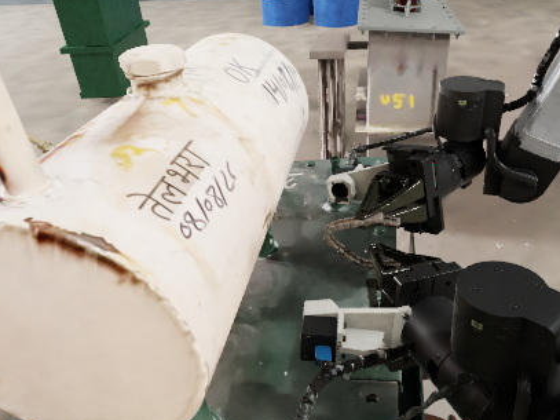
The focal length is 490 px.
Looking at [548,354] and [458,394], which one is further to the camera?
[458,394]

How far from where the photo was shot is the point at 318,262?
0.684m

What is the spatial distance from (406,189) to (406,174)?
24mm

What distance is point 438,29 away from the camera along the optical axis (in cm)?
173.6

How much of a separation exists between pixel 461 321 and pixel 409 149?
249 millimetres

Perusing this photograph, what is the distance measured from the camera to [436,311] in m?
0.390

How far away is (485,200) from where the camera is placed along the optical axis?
88.20 inches

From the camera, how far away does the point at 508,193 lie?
0.536 metres

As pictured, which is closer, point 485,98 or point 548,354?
point 548,354

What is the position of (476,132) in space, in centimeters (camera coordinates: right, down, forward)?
(22.3, -8.7, 54.0)

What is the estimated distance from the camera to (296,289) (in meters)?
0.640

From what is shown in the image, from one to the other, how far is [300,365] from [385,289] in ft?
0.541

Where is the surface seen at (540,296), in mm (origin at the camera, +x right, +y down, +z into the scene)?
(161, 54, 292)

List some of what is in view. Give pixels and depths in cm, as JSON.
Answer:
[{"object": "metal link band", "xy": [347, 252], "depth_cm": 51.2}]

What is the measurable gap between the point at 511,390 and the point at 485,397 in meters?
0.019

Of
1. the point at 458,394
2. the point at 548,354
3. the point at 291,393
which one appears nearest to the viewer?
the point at 548,354

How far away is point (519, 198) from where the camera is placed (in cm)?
53.4

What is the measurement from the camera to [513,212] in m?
2.134
